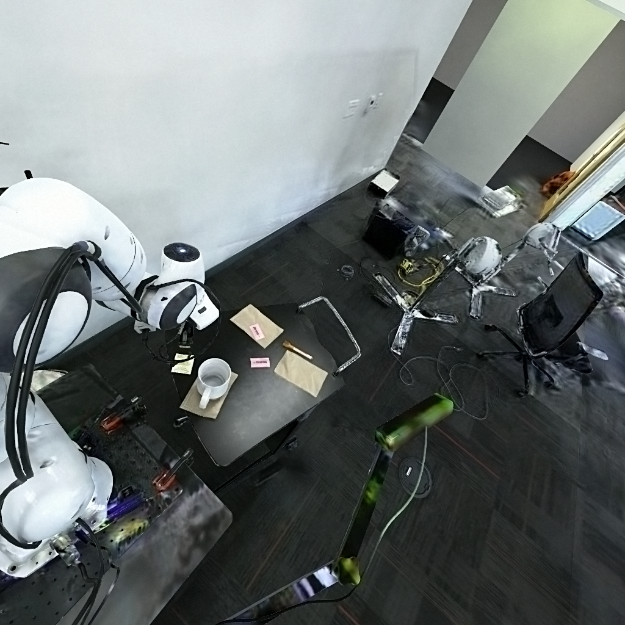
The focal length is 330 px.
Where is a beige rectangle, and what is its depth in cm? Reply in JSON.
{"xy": [294, 370], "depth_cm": 111.4}
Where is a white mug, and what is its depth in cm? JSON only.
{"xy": [215, 381], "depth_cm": 98.4}
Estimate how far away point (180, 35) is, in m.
1.17
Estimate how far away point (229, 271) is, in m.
2.58
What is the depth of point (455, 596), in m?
1.75
